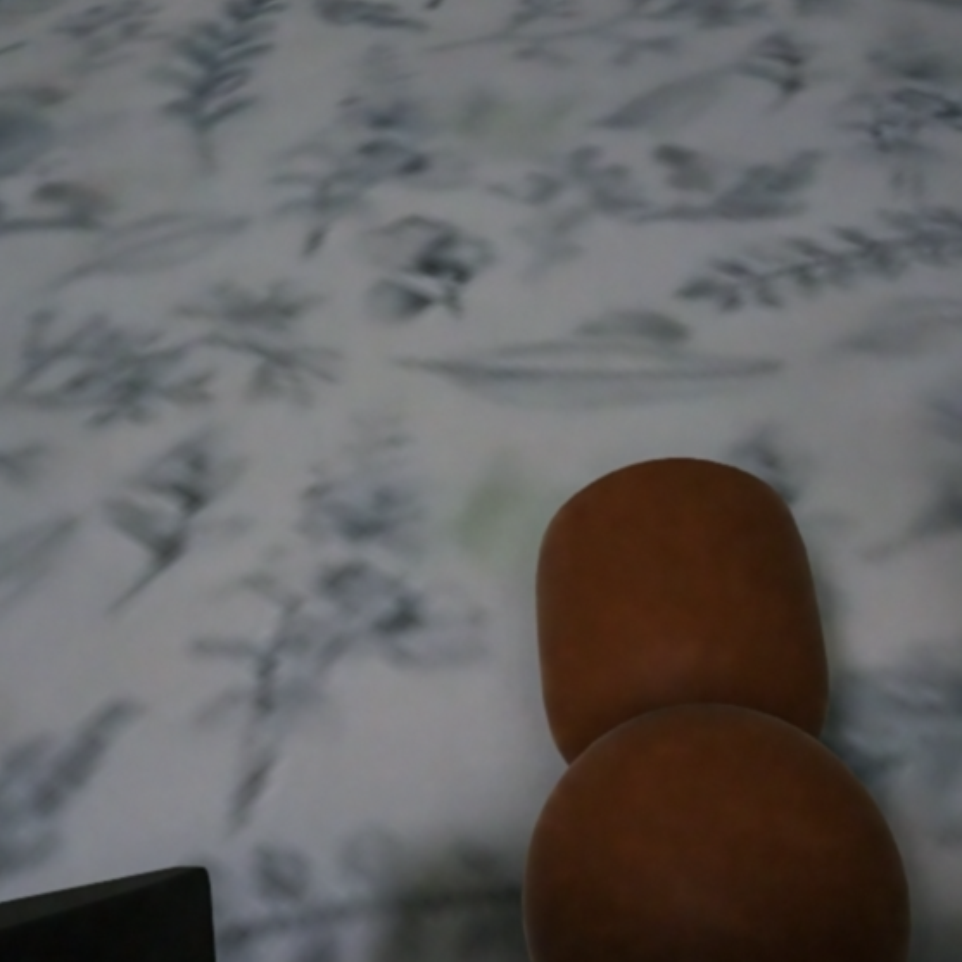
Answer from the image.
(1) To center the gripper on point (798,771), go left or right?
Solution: Right.
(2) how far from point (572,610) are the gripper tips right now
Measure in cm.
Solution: ~3.9 centimeters.
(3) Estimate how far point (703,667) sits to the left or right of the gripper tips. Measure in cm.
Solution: Right by 0.5 centimeters.
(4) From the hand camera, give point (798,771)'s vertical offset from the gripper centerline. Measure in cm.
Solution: Up by 1.2 centimeters.
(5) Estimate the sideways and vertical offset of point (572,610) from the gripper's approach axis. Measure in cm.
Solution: Left by 0.7 centimeters / up by 2.0 centimeters.
